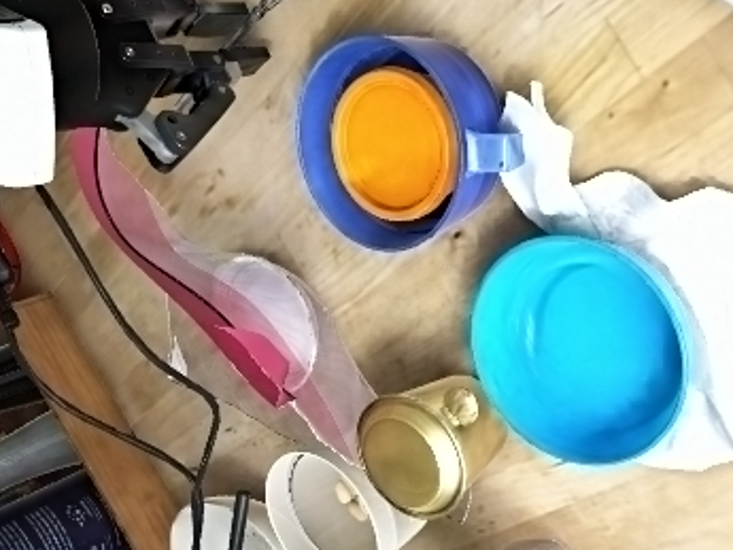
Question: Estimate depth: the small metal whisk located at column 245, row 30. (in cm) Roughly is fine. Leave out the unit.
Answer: 58

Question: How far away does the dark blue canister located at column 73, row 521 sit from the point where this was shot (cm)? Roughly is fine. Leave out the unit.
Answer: 73

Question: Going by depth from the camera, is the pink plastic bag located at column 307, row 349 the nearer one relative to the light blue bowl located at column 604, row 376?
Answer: Nope

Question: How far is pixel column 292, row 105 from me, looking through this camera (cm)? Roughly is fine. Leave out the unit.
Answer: 58

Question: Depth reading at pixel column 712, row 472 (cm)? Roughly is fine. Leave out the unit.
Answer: 46

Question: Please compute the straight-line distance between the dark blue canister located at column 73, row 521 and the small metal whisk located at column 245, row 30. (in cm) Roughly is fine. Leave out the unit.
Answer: 40

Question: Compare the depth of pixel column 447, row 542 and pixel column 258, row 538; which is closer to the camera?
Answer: pixel column 447, row 542

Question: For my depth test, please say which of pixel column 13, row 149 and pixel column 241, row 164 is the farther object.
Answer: pixel column 241, row 164

